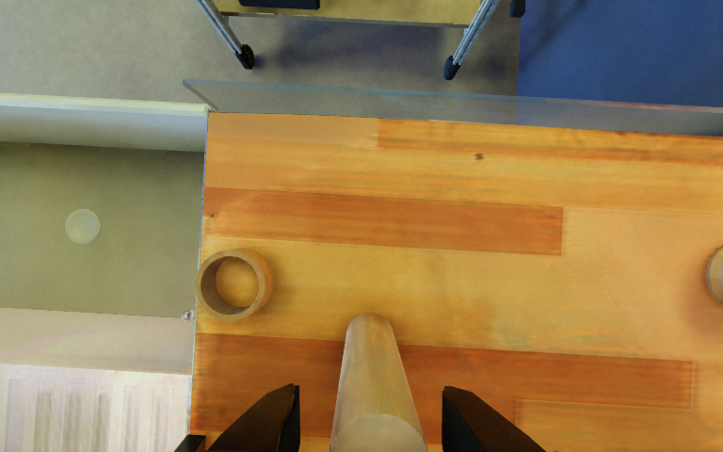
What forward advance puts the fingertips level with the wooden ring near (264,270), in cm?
Looks like 4.5 cm.
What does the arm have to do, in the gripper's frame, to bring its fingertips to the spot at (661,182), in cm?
The spot at (661,182) is 18.2 cm to the right, 10.6 cm up and 5.2 cm forward.
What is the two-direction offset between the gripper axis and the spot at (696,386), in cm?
The sideways and vertical offset from the gripper's axis to the spot at (696,386) is 20.2 cm to the right and 1.9 cm down.
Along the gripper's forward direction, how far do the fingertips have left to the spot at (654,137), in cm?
That'd be 4.9 cm.
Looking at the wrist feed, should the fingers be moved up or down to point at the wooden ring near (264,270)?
Should be up.
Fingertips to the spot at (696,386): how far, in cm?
Something like 21.3 cm.
